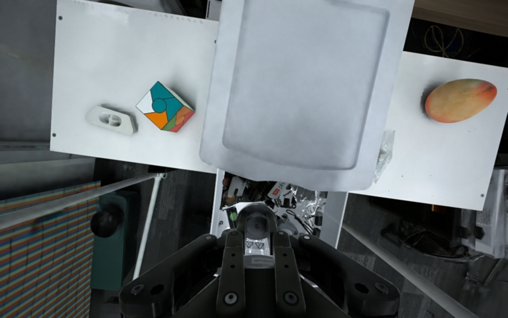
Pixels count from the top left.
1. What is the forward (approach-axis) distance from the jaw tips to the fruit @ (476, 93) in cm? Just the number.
10.5
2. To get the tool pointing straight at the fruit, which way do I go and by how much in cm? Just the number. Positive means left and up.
(-35.0, 16.2)
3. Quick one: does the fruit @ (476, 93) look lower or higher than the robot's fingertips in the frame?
higher
